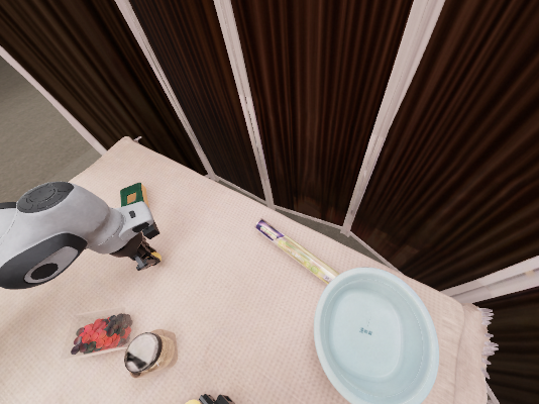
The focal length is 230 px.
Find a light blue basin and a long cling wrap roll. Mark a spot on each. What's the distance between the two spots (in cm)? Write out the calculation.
Light blue basin: pixel (368, 360), depth ~ 53.0 cm
Long cling wrap roll: pixel (289, 245), depth ~ 65.5 cm
Gap in the image plane ~ 29.3 cm
Depth gap = 65.5 - 53.0 = 12.5 cm
Total distance = sqrt(gap in the image plane**2 + depth gap**2) = sqrt(29.3**2 + 12.5**2) = 31.9 cm
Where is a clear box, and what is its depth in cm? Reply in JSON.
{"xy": [127, 337], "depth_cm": 55.3}
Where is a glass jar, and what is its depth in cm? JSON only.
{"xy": [170, 349], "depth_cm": 51.8}
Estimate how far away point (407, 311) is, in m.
0.551
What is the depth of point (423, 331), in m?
0.496
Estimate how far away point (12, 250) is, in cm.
35.9
